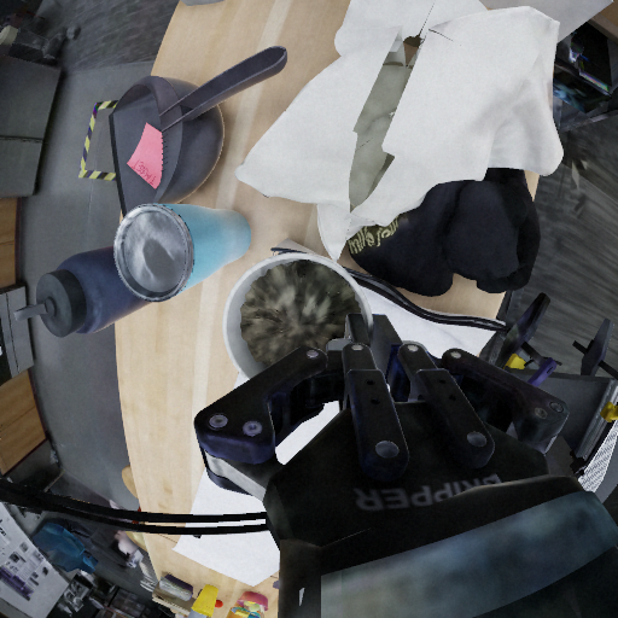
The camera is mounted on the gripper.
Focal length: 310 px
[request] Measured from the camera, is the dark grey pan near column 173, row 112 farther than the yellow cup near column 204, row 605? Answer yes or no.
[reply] no
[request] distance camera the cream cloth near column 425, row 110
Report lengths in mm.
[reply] 180 mm
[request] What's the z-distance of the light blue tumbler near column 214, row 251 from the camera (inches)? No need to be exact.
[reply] 11 in
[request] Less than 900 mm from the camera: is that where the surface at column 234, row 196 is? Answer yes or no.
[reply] yes
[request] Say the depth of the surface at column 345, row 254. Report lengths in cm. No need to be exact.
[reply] 39 cm
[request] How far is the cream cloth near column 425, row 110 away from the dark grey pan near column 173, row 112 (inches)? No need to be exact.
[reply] 11 in
